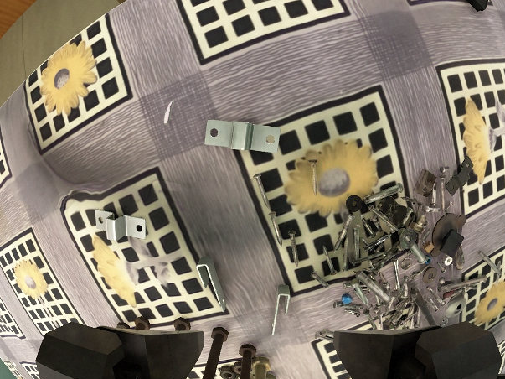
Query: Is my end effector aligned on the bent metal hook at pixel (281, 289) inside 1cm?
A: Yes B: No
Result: B
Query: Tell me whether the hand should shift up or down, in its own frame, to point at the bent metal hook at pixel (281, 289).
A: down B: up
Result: B
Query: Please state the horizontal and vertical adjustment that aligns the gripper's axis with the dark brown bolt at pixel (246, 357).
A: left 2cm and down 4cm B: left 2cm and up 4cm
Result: A
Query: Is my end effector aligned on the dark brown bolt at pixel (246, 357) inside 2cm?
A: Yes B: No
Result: B
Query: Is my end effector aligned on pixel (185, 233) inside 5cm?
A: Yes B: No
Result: B
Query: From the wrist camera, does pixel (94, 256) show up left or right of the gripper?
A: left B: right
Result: A
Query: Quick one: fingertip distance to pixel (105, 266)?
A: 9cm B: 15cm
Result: B
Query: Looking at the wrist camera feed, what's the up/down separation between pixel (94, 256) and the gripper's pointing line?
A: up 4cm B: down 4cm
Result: A
